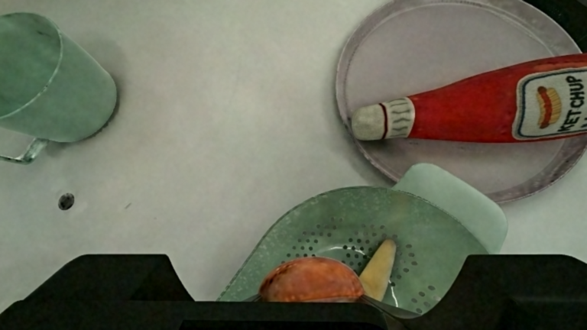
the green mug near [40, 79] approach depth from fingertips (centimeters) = 22.6
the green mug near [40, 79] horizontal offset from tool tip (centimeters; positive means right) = -35.1
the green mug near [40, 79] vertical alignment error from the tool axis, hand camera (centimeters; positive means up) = +10.6
